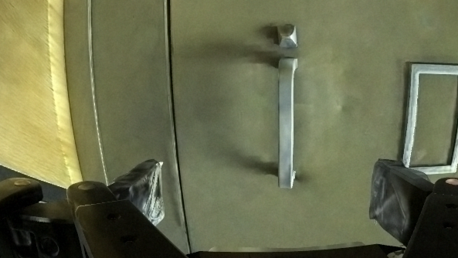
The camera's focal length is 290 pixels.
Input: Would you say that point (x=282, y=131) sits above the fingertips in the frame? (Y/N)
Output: Y.
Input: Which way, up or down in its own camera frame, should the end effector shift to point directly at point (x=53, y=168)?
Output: Down.
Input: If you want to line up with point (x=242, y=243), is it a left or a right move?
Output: Left.
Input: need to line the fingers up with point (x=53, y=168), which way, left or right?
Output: Left.
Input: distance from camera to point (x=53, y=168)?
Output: 23.1 centimeters.
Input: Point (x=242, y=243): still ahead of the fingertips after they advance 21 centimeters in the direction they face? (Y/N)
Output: N.
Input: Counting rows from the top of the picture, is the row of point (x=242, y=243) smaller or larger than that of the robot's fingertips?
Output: Larger.
